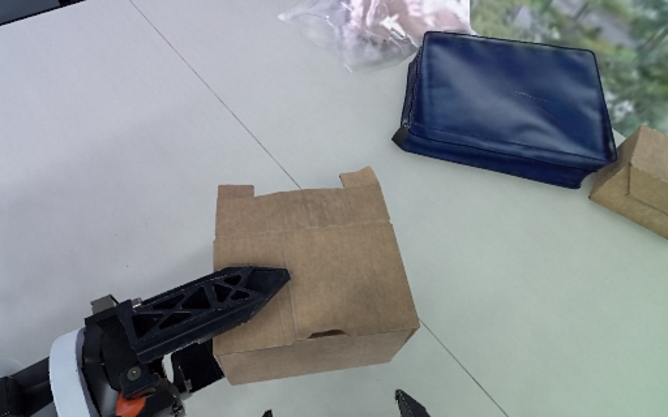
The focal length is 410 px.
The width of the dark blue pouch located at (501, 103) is 0.235 m.
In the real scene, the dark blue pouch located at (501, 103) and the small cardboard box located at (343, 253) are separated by 0.329 m, point to point.
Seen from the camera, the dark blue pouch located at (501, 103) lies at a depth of 0.458 m.
